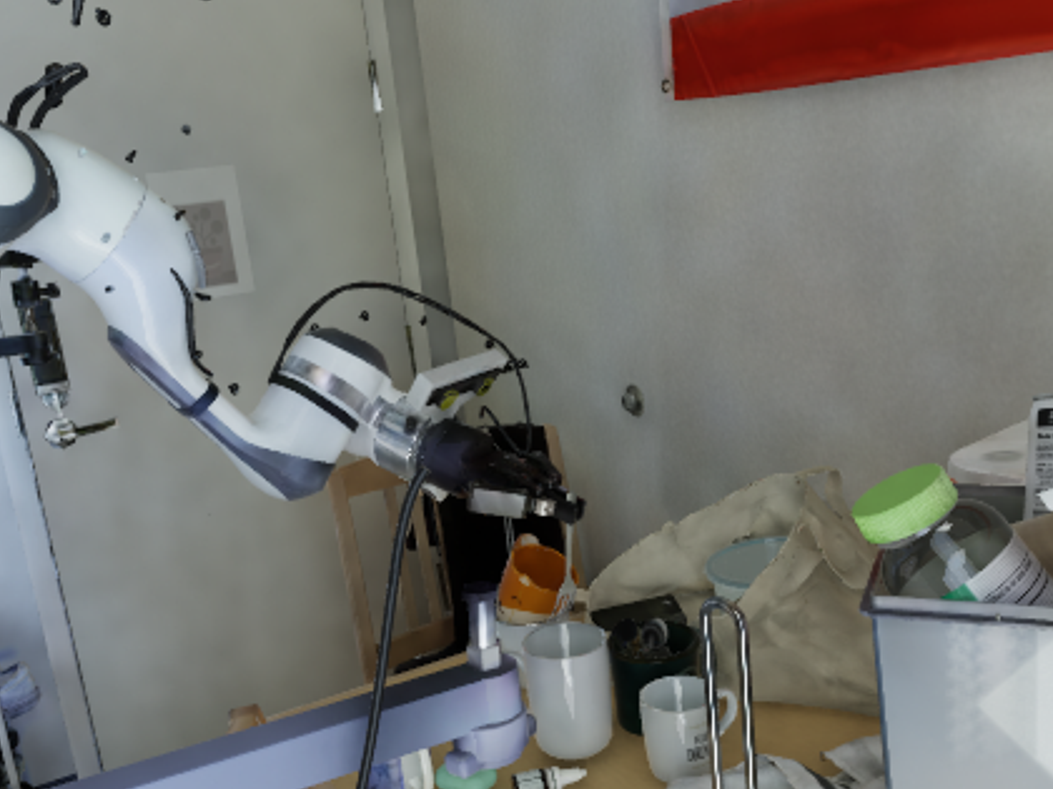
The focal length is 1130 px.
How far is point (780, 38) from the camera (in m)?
1.620
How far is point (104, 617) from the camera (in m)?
2.563
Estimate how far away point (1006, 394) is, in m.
1.416
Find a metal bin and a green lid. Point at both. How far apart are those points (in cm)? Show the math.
Metal bin: pixel (971, 772), depth ≈ 65.5 cm
Green lid: pixel (906, 509), depth ≈ 63.9 cm
Gap in the image plane ≈ 15.9 cm
Depth gap = 65.5 - 63.9 = 1.6 cm
Straight-line distance = sqrt(gap in the image plane^2 + depth gap^2) = sqrt(15.9^2 + 1.6^2) = 16.0 cm
